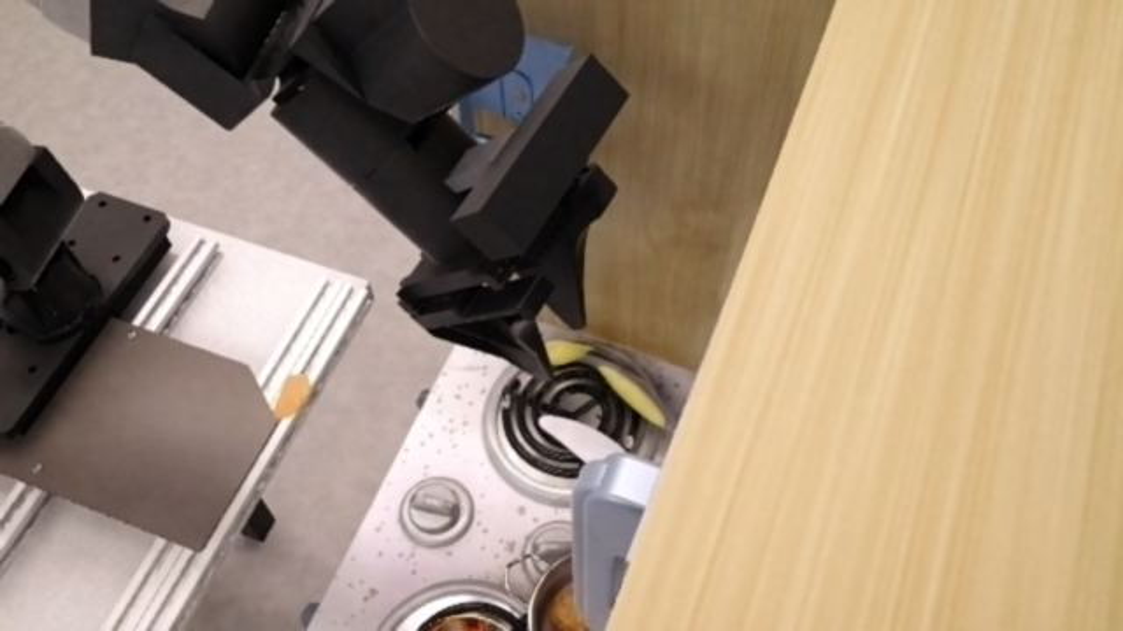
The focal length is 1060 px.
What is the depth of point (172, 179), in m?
1.731
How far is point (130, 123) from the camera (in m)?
1.800
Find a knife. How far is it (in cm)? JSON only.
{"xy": [576, 432], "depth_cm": 76.7}
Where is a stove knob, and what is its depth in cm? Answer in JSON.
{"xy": [429, 502], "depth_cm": 74.4}
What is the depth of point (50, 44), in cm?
191.0
